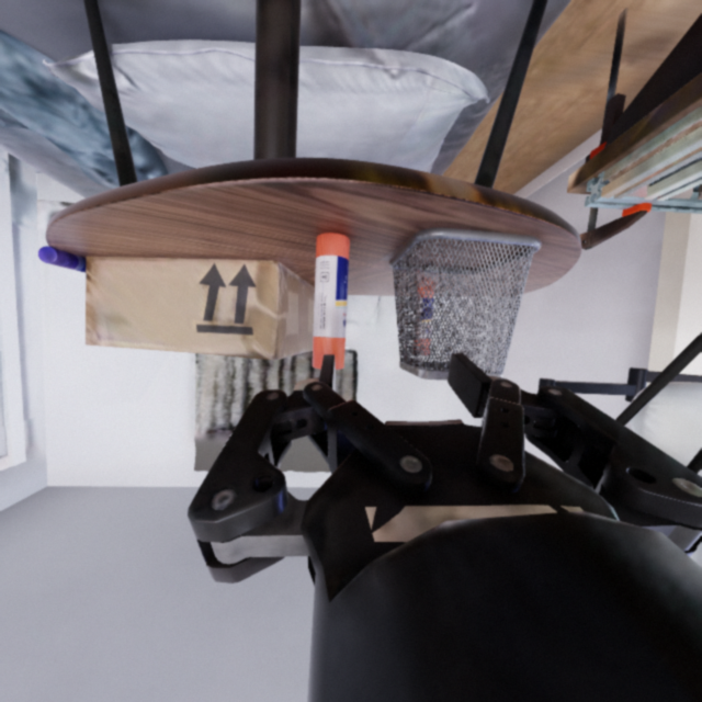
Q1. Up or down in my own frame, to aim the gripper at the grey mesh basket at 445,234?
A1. up

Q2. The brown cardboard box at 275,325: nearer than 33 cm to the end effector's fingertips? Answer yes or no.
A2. Yes.

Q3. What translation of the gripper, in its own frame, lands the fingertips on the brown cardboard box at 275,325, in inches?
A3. 4.2 to the left, then 0.5 down, then 4.8 forward

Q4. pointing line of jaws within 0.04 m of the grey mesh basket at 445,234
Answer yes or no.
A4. No.

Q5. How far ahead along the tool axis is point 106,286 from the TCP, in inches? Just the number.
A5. 6.1

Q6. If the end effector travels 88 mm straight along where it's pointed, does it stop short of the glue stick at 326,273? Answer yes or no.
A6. No.

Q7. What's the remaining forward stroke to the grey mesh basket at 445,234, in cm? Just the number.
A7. 3.7

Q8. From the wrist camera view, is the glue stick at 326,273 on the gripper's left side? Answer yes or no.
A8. Yes.

